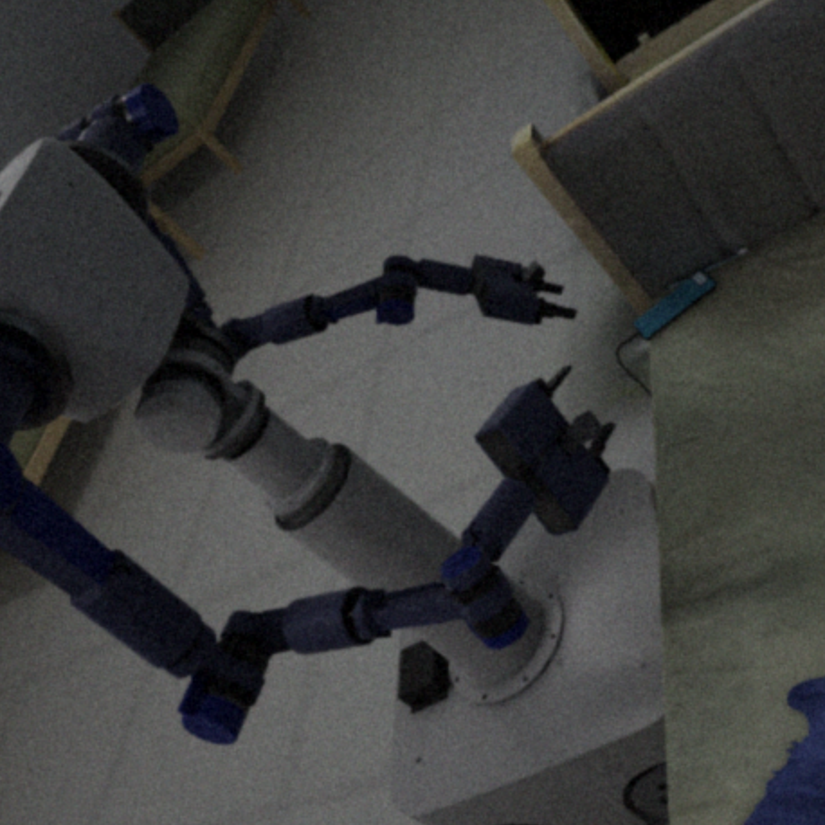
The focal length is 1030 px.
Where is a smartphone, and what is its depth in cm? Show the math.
Location: (651, 321)
Edge pixels: (639, 332), (711, 276)
Apparent span = sqrt((711 - 639)**2 + (332 - 276)**2) = 91 px
True span ~ 15.7 cm
Distance from the camera = focal length * true span / apparent span = 1030 * 15.7 / 91 = 177.7 cm
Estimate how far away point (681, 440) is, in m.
1.60
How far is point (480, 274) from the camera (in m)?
1.67
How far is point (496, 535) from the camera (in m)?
1.03
